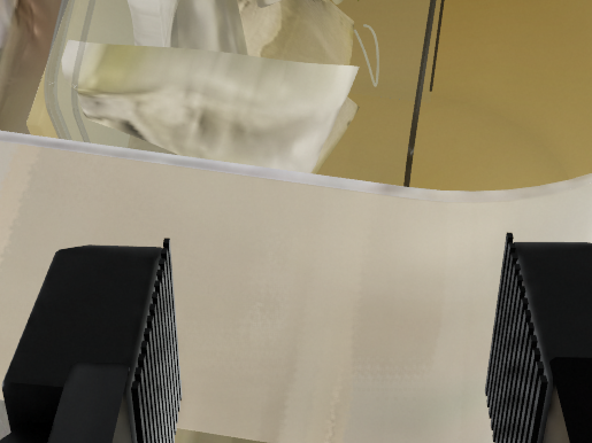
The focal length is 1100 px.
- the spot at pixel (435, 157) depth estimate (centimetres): 34.4
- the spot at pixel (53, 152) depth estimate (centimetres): 17.2
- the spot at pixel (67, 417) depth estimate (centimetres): 6.9
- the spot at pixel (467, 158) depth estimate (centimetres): 34.4
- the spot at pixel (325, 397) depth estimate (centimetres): 25.6
